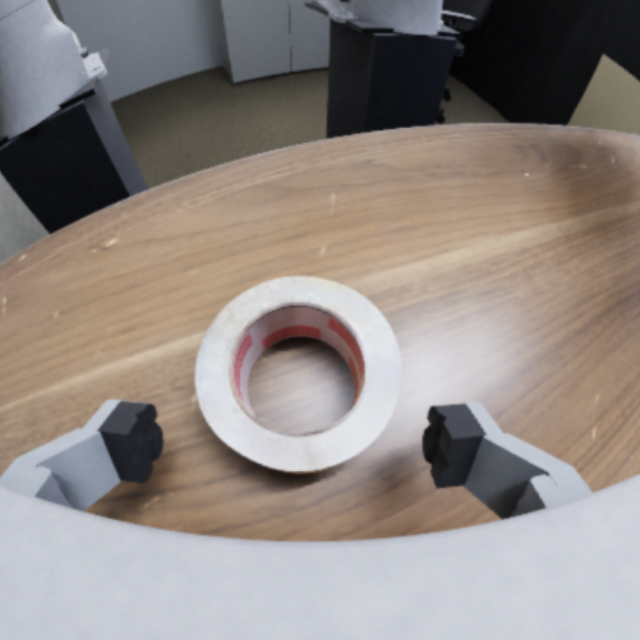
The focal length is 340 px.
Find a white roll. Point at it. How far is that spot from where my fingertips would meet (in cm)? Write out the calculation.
Where the fingertips would meet: pixel (290, 425), depth ≈ 9.3 cm
White roll: pixel (243, 342), depth ≈ 11.4 cm
Ahead = object depth − fingertip depth = 11.4 − 9.3 = 2.1 cm
Right of the fingertips ≈ -1.7 cm
Down from the fingertips ≈ -2.2 cm
Distance = √(ahead² + right² + down²) = √(2.1² + (-1.7)² + (-2.2)²) = 3.5 cm
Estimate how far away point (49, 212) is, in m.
0.353
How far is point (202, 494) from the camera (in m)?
0.114
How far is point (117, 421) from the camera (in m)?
0.076
